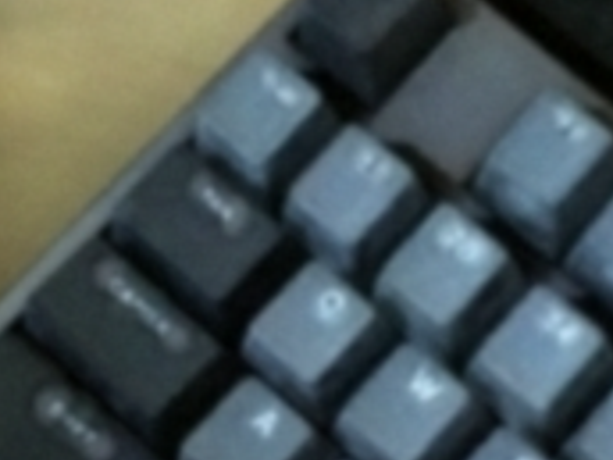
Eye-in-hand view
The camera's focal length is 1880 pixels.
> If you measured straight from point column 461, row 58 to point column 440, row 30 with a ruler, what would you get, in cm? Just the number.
0.6
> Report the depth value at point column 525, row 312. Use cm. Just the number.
27.2
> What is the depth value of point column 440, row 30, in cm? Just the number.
29.9
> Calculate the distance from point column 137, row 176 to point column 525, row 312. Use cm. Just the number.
6.8
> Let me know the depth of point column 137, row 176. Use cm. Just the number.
30.2
